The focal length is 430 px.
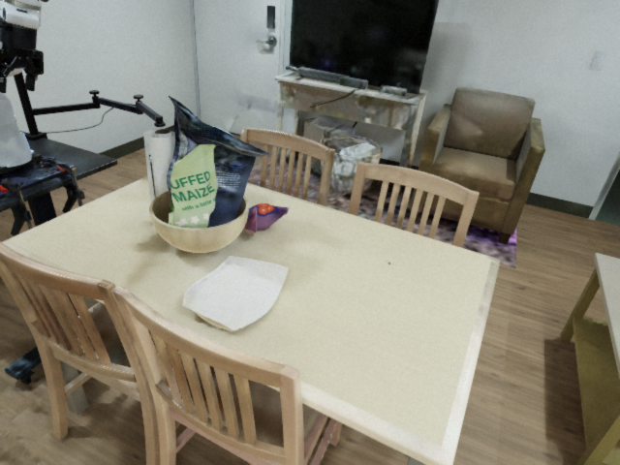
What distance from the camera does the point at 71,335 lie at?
1.150 metres

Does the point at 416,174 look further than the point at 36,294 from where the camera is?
Yes

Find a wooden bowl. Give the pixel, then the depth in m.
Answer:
(194,241), 1.148 m

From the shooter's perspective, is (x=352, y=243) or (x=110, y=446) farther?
(x=110, y=446)

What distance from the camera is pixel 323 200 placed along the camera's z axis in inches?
73.01

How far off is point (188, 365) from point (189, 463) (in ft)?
2.670

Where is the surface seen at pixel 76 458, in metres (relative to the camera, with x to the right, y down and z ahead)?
(-0.818, 0.790, 1.493)

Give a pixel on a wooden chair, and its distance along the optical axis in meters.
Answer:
(293, 142), 1.881 meters

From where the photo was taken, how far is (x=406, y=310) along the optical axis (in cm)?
110.4

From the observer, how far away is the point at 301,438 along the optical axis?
96.1cm

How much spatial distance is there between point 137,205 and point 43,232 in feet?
0.955

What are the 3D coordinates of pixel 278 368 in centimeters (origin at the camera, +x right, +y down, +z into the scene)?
(-5.8, 25.2, 79.1)

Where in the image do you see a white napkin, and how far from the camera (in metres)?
[257,293], 1.098 metres

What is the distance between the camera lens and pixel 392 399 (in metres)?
0.871

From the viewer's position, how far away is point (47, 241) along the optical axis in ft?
4.111

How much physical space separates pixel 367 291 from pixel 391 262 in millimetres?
169

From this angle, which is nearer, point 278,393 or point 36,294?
point 36,294

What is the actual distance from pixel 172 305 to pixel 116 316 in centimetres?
12.8

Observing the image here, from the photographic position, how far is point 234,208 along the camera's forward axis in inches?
49.80

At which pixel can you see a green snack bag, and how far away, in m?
(189, 201), 1.123 m

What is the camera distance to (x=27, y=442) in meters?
1.530
